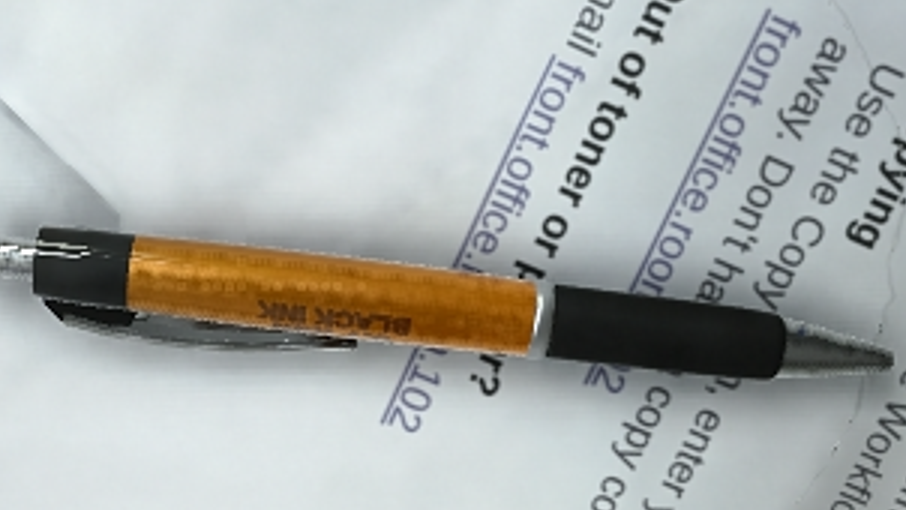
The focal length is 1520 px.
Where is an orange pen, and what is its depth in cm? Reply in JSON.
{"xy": [439, 292], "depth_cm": 22.5}
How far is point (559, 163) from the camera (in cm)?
23.2
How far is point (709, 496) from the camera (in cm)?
24.4
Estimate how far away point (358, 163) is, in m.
0.229
